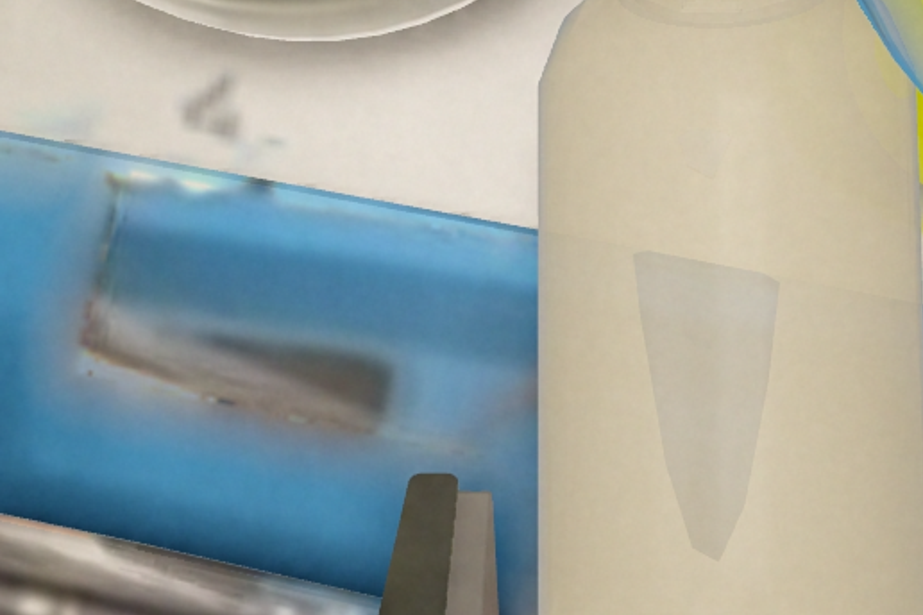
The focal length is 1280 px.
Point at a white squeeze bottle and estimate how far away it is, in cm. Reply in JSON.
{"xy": [796, 513], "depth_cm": 10.3}
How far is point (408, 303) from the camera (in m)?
0.139
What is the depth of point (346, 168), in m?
0.143
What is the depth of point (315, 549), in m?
0.138
